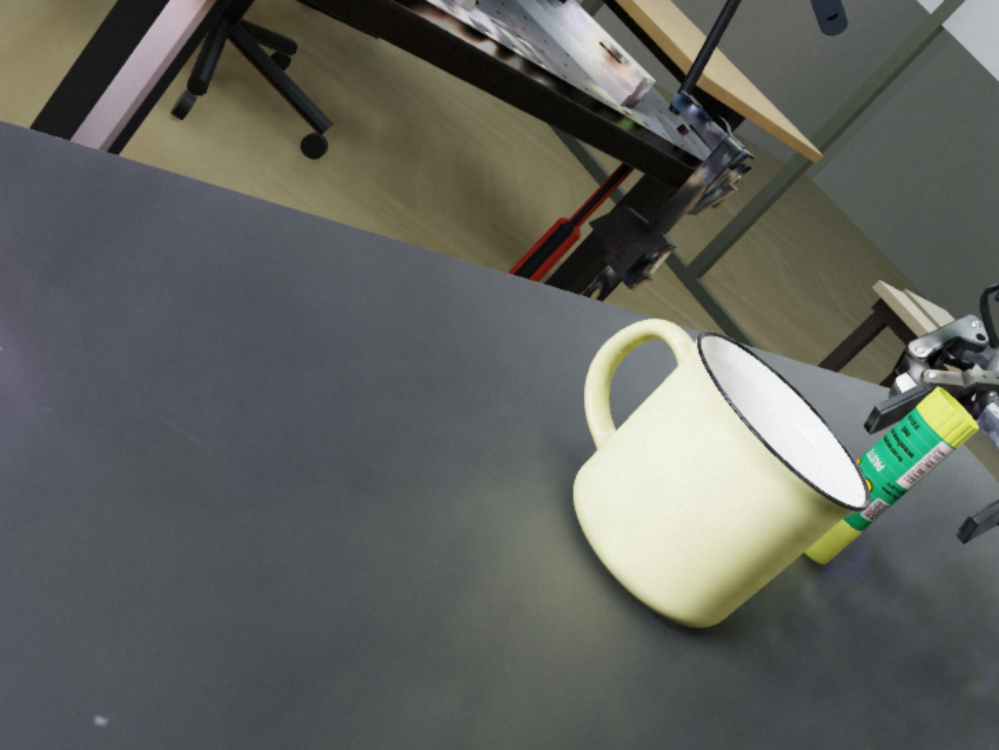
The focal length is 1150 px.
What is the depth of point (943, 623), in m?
0.712
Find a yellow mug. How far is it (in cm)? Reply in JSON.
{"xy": [742, 429], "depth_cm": 42.2}
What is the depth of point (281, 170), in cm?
241.3
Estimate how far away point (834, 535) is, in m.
0.621
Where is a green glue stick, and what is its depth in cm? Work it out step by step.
Location: (939, 433)
Opposite edges: (881, 438), (919, 481)
Span in pixels = sqrt((919 - 881)^2 + (481 - 438)^2) = 57 px
Physical span ≈ 2.9 cm
Depth = focal length * physical span / span in pixels = 1150 * 2.9 / 57 = 58.5 cm
